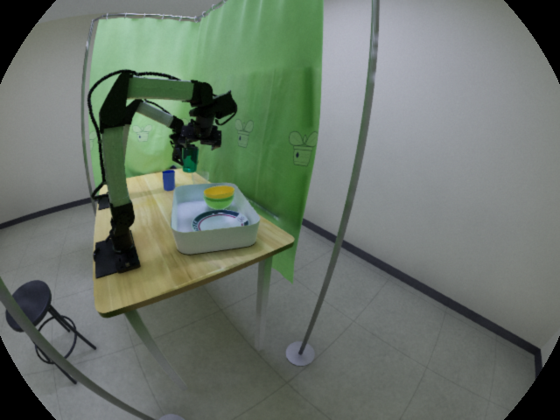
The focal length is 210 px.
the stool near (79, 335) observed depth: 59.3 centimeters
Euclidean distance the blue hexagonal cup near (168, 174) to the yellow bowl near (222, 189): 30.9 centimeters
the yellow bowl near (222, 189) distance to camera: 82.9 centimeters
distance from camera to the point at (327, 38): 150.6 centimeters
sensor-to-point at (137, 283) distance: 40.1 centimeters
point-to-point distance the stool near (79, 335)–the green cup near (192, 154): 112.9 centimeters
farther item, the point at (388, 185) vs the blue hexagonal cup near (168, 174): the point at (388, 185)
